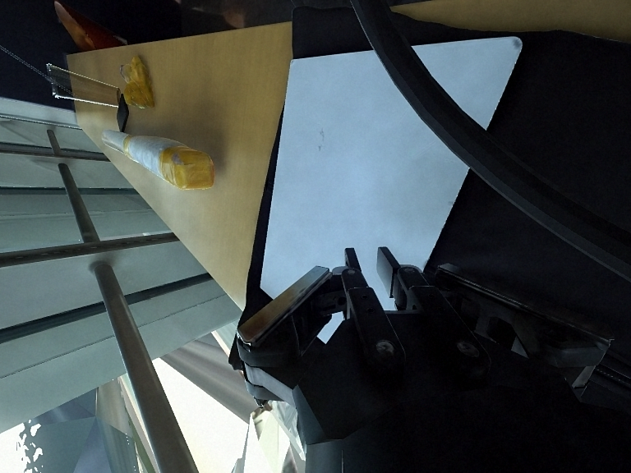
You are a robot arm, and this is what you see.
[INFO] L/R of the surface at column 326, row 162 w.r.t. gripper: left
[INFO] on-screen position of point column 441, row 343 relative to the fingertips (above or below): below
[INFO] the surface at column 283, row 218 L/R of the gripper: left
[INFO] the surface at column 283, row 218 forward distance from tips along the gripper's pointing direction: 114 mm
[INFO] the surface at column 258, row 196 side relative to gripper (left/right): left
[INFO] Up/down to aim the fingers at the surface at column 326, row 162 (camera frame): up
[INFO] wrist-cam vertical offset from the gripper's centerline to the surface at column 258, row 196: up by 17 mm
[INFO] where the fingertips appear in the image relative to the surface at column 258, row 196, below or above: below
